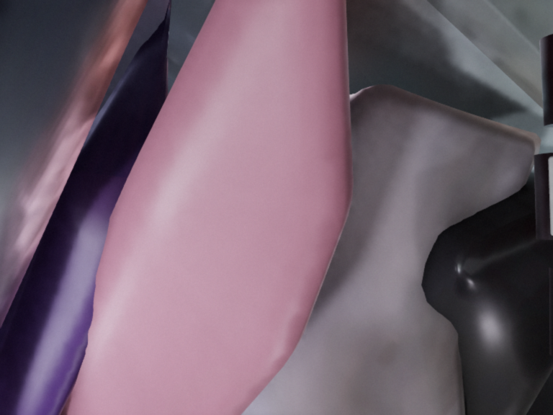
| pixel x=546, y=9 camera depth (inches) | 9.1 |
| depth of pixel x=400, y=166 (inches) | 8.8 |
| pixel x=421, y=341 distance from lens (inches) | 9.5 |
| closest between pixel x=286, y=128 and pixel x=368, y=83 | pixel x=286, y=128 |
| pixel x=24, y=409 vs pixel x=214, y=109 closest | pixel x=214, y=109 |
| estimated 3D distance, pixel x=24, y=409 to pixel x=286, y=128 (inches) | 5.5 |
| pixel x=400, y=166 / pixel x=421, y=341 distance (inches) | 3.2 |
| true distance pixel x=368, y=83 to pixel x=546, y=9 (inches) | 5.0 |
